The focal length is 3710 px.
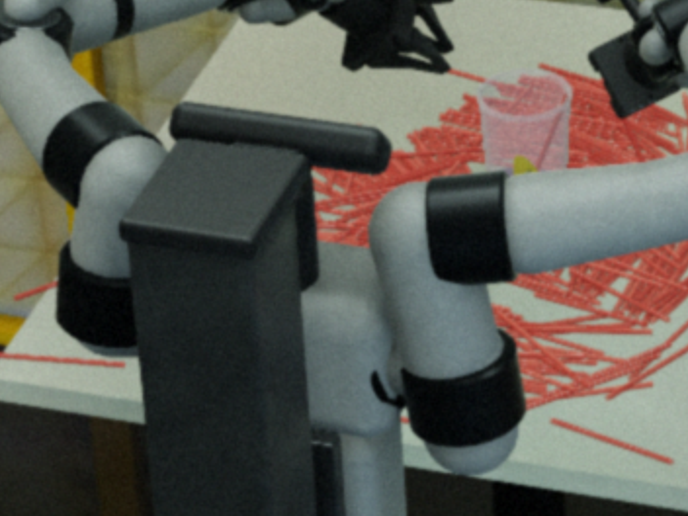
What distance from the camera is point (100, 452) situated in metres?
4.63

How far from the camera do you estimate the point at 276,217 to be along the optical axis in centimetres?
280.4

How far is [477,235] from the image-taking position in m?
2.88

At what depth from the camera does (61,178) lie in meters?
3.02

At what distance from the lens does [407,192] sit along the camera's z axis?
2.91 m

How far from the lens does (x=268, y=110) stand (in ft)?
12.60

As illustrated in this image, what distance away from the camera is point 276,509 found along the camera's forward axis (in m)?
2.92
